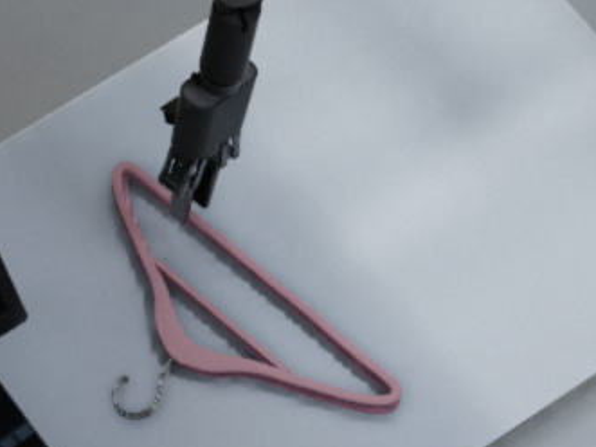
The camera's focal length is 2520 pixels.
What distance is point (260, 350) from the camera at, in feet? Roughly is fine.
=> 9 ft.
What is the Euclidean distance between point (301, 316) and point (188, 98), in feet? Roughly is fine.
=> 1 ft.
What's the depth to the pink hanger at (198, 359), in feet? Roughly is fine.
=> 9 ft.
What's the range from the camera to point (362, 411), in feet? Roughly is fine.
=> 9 ft.
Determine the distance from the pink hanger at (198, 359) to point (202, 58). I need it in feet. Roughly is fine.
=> 1 ft.
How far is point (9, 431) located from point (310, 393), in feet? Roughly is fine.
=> 1 ft.
